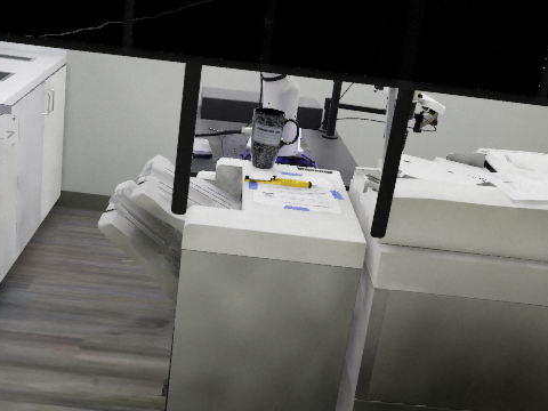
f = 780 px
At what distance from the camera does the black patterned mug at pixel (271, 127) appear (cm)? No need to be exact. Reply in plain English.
The black patterned mug at pixel (271, 127) has a depth from the camera of 210 centimetres.

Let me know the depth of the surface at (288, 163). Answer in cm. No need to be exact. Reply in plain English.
The camera sees the surface at (288, 163) at a depth of 251 centimetres.

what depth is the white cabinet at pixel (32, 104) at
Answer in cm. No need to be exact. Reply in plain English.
The camera is separated from the white cabinet at pixel (32, 104) by 344 centimetres.

